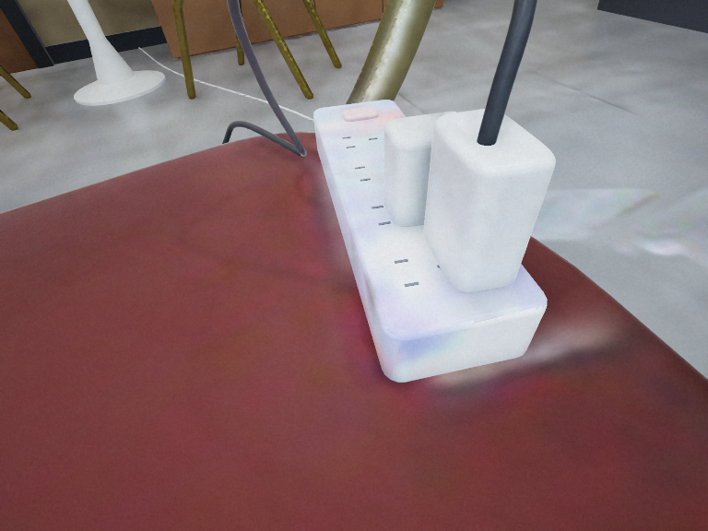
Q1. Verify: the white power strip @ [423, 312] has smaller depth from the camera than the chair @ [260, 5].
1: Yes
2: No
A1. 1

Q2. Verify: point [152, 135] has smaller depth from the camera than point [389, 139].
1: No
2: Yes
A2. 1

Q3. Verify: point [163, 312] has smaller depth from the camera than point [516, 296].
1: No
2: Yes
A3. 1

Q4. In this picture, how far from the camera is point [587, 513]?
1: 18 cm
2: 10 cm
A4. 2

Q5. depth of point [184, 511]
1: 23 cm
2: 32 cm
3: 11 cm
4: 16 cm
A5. 3

